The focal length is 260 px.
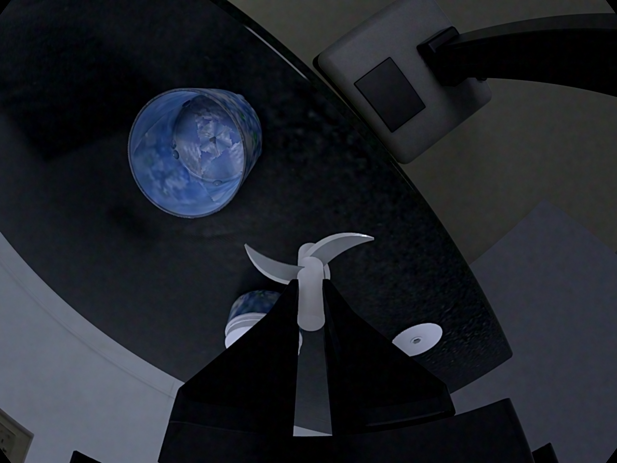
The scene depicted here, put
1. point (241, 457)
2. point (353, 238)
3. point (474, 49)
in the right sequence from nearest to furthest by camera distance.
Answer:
point (241, 457) → point (353, 238) → point (474, 49)

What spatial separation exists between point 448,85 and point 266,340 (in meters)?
0.852

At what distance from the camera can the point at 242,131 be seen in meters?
0.142

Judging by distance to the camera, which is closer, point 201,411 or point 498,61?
point 201,411

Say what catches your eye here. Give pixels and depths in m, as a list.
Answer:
- blue patterned cup (199, 145): 0.208 m
- white round lid (426, 337): 0.346 m

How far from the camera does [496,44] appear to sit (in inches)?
12.08

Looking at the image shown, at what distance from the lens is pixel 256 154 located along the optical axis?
188 millimetres

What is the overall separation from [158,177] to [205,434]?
19.2 centimetres

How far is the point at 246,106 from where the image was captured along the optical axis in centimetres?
17.4

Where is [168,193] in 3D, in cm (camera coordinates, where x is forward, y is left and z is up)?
(18.0, 10.8, 3.0)

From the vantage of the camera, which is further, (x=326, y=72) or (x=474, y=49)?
(x=326, y=72)

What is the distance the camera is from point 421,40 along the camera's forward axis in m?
0.600

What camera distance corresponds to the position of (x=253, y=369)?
0.164 ft

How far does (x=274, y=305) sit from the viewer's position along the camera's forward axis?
8.4 cm

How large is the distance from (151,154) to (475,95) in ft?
3.109

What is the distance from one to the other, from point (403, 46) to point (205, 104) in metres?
0.729

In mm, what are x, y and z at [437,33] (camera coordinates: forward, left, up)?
(544, -383, 586)

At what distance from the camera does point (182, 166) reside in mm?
214
